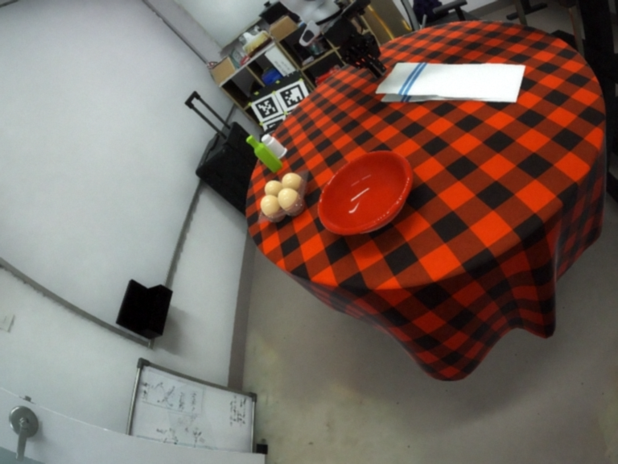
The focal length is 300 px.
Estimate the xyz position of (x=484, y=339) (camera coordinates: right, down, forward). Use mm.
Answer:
(320, 196, 448)

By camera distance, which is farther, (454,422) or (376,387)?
(376,387)

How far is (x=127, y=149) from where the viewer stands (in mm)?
1325

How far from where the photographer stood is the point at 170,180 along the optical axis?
5.036 feet

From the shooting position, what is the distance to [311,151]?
71.7 centimetres

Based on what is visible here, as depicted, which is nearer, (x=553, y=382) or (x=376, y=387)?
(x=553, y=382)

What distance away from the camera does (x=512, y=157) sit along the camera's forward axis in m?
0.36

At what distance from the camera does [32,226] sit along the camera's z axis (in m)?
0.77

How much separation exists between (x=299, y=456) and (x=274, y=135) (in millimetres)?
1249

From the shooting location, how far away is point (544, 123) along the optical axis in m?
0.34

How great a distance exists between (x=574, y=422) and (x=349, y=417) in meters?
0.82

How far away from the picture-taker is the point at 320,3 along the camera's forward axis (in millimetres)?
525

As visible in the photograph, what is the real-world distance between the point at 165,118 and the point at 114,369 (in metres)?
1.50

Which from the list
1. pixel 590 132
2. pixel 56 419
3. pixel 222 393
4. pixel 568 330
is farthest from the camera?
pixel 222 393

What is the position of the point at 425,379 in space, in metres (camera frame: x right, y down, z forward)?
(0.416, 0.525, 0.912)

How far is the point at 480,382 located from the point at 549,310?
0.59 meters

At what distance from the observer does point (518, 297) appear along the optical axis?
38.1 cm
